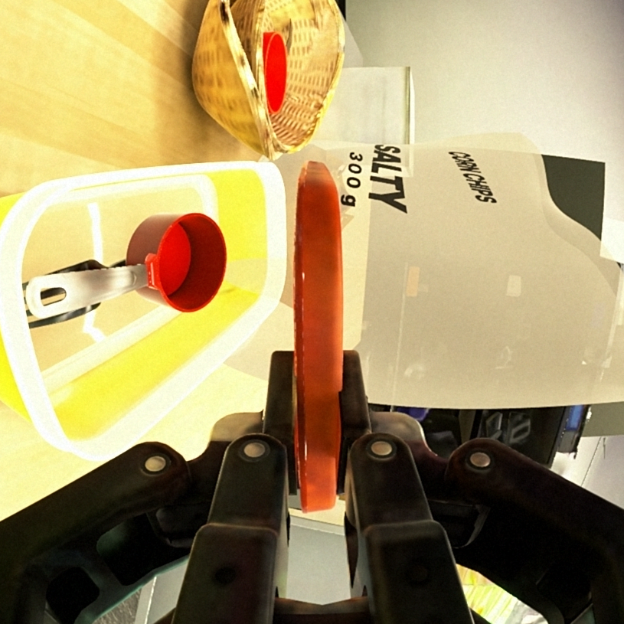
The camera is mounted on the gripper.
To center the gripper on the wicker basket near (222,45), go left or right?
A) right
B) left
B
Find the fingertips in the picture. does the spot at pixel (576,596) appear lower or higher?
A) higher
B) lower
B
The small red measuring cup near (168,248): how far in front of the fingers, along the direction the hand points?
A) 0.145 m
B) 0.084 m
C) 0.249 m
A
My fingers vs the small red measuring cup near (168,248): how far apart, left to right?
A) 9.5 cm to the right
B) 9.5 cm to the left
B
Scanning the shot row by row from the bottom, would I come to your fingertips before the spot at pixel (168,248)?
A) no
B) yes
B
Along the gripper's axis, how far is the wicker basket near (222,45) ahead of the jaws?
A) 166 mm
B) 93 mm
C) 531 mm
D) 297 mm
A
